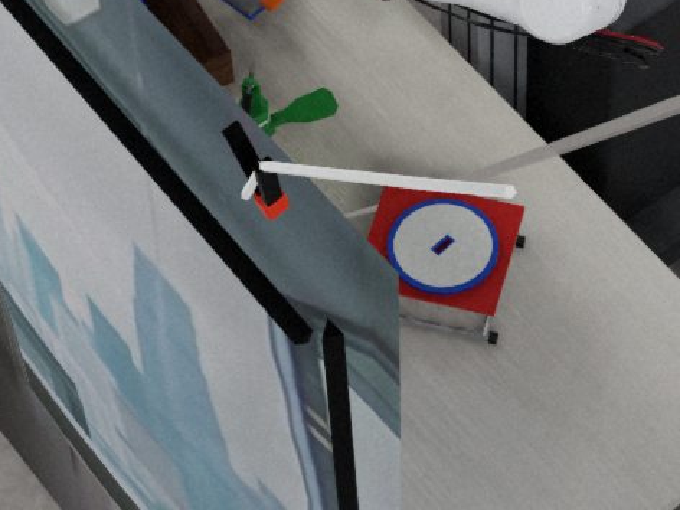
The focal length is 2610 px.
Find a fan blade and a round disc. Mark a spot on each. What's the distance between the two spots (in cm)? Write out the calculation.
Fan blade: pixel (304, 105), depth ≈ 316.7 cm
Round disc: pixel (468, 239), depth ≈ 318.6 cm
Difference across the image ≈ 26.0 cm
Depth difference = 318.6 - 316.7 = 1.9 cm
Straight-line distance = sqrt(difference across the image^2 + depth difference^2) = sqrt(26.0^2 + 1.9^2) = 26.1 cm
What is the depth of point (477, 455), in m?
3.099
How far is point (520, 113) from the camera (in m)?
3.890
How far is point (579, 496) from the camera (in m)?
3.057
